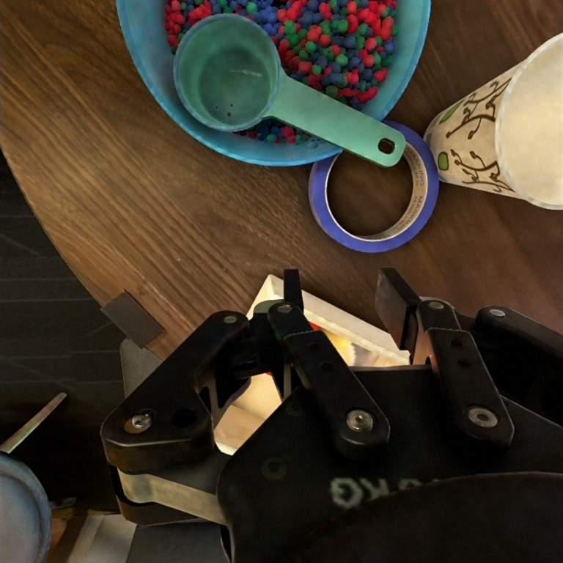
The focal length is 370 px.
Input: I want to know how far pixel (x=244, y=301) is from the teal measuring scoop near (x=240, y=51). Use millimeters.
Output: ~183 mm.
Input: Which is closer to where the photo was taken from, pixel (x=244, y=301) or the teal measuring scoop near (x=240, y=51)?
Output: The teal measuring scoop near (x=240, y=51).
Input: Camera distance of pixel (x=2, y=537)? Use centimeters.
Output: ~104.1 cm.
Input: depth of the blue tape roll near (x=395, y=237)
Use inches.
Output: ~11.3 in.
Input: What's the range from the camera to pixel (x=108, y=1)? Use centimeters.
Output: ~25.0 cm.
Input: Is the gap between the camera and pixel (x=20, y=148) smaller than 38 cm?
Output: Yes.
